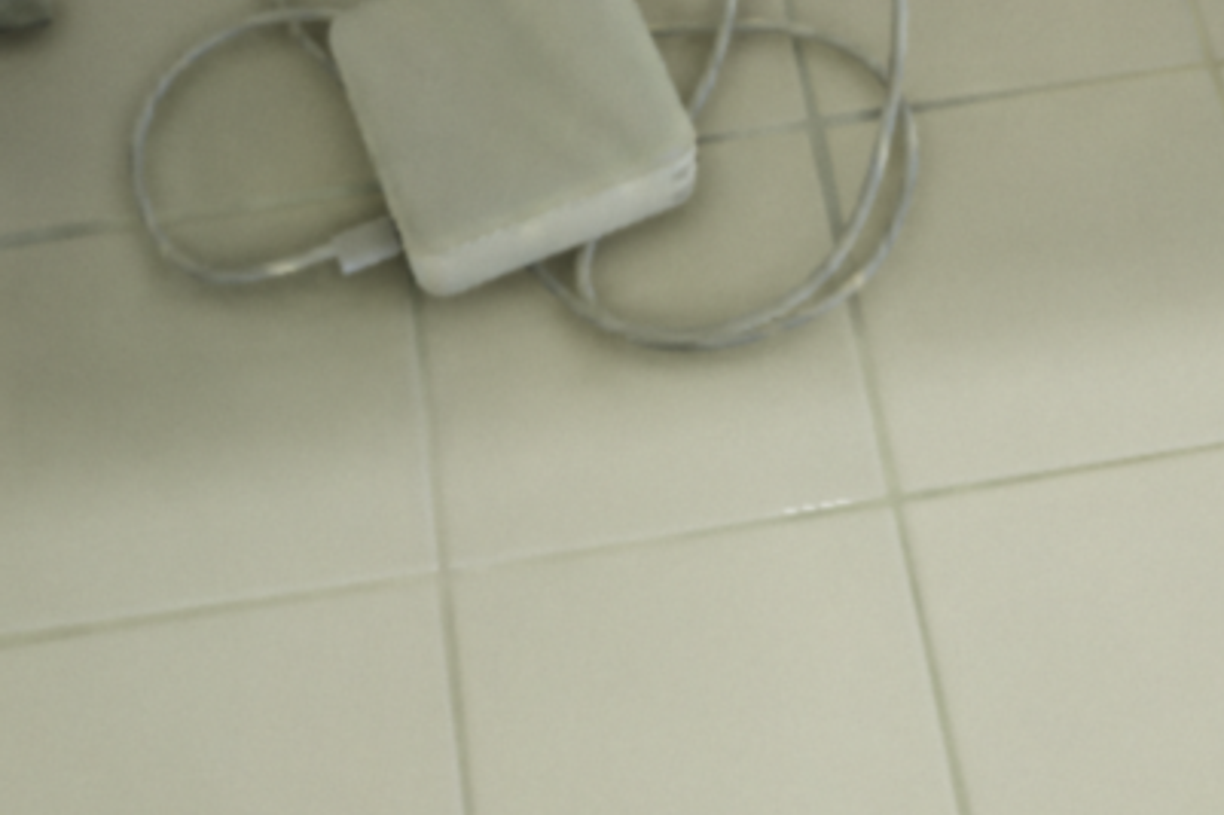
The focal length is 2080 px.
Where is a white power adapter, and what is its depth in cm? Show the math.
Pixel: (496, 141)
Edges: (372, 161), (659, 55)
Apparent size = √((659 - 372)² + (161 - 55)²) = 306 px
Physical size ≈ 7.7 cm
Depth = focal length · physical size / apparent size = 2080 · 7.7 / 306 = 52.3 cm
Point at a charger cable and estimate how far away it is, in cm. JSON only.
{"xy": [697, 337], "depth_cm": 50.9}
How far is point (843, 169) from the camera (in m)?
0.555
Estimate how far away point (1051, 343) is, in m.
0.531
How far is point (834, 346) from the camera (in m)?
0.531
